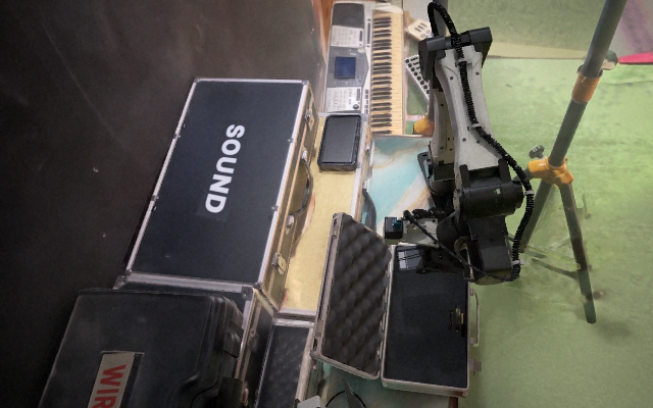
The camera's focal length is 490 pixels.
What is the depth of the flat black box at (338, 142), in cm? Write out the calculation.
Real size ~ 9.2 cm
Endpoints: (321, 140), (361, 145)
Size in pixels = sqrt((361 - 321)**2 + (145 - 140)**2) = 40 px
Depth = focal length * real size / size in pixels = 490 * 9.2 / 40 = 112.7 cm
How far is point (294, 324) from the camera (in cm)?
91.2
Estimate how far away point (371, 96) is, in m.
2.169
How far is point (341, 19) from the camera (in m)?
2.413
